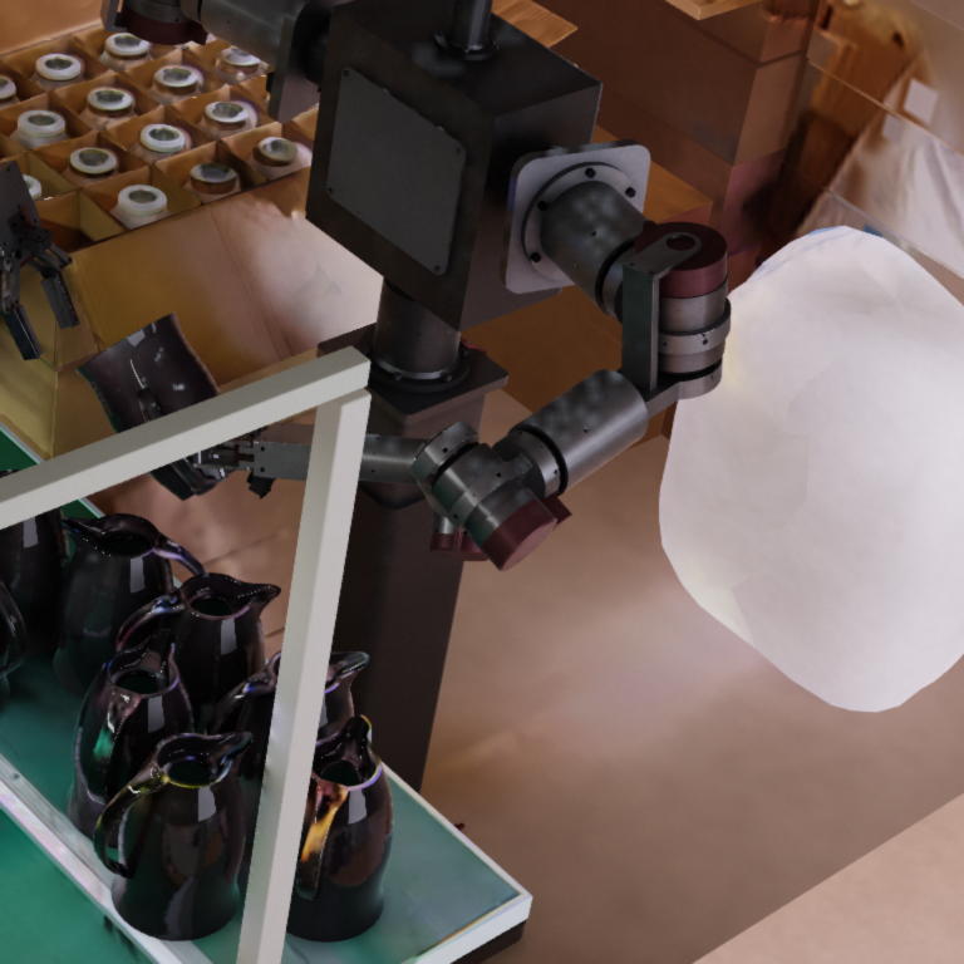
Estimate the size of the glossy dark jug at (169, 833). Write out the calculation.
True size: about 21.0 cm
Opposite edges: (162, 939), (176, 734)
Apparent size = sqrt((176 - 162)^2 + (939 - 734)^2) = 205 px
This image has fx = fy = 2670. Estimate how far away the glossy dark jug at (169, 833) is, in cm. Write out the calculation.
Depth = focal length * true size / apparent size = 2670 * 21.0 / 205 = 273.5 cm
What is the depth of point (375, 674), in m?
3.351
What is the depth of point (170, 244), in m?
3.227
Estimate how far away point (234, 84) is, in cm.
355.4
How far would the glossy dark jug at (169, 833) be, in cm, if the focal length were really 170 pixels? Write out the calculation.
Depth = focal length * true size / apparent size = 170 * 21.0 / 205 = 17.4 cm
